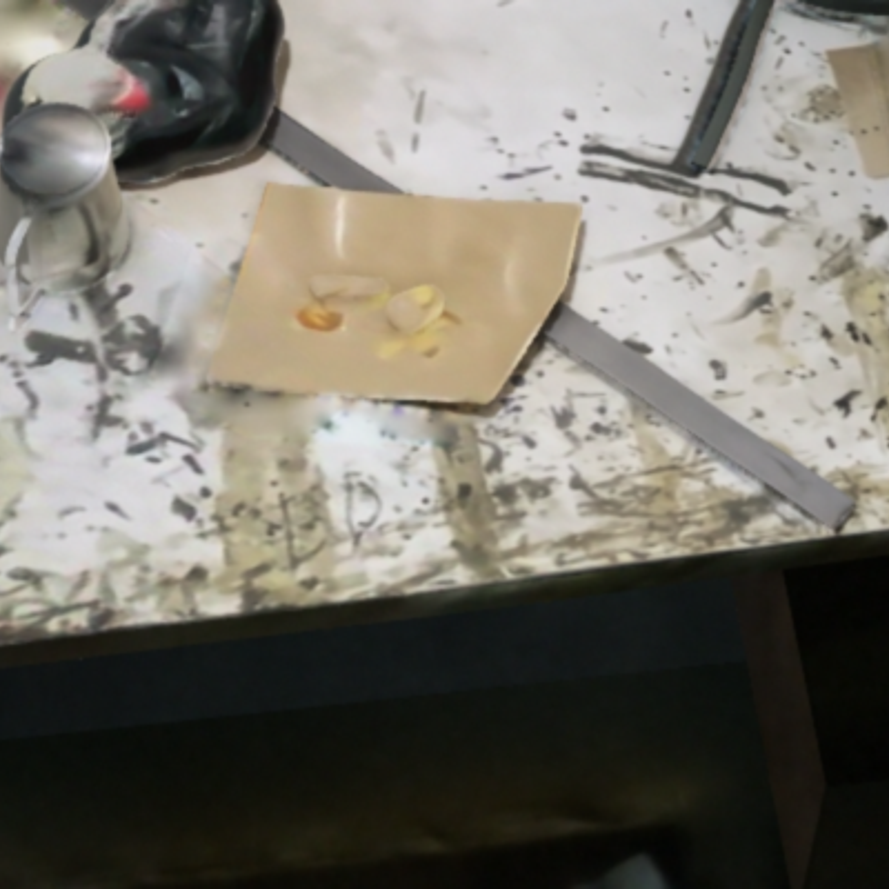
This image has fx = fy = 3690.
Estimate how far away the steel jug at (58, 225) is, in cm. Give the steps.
Real size ≈ 13.7 cm
Edge pixels: (33, 106), (73, 291)
Size in the image = √((73 − 33)² + (291 − 106)²) = 189 px
Depth = focal length × real size ÷ size in the image = 3690 × 13.7 ÷ 189 = 267.5 cm
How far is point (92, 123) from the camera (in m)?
2.640
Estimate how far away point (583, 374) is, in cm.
263.7
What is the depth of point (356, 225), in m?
2.703
